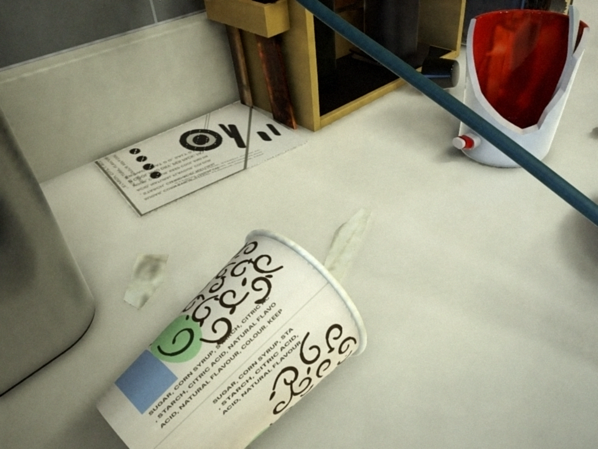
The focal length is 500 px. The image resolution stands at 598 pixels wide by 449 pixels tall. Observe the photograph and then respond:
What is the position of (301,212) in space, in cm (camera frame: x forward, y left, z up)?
(40.2, -0.2, 1.0)

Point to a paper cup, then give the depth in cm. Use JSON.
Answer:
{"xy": [183, 380], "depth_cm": 21.1}

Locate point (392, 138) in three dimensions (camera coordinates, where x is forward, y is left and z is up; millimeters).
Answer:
(483, -91, 83)

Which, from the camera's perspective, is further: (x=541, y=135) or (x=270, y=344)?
(x=541, y=135)

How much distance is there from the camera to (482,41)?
42.9 cm

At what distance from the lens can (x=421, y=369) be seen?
0.922 ft

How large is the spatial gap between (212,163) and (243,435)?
11.56 inches

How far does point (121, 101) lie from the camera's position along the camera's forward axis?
483 mm

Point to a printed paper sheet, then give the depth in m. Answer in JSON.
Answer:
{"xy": [211, 157], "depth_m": 0.475}

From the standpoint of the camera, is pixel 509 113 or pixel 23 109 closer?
pixel 23 109

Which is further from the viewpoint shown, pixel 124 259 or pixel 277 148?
pixel 277 148

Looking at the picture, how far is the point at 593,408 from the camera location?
0.256 metres

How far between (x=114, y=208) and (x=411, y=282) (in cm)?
25.6

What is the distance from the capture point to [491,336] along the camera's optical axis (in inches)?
11.62

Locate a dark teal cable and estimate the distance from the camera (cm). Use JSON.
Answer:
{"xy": [477, 122], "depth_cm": 27.1}

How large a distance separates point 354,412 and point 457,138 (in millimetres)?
261

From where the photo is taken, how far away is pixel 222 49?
531 millimetres

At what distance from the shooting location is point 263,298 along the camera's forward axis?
0.229m

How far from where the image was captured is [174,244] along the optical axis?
38.2 cm

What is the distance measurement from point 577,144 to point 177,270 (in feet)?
1.211

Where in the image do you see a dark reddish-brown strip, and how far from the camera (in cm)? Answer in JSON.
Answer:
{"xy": [275, 64], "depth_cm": 48.1}
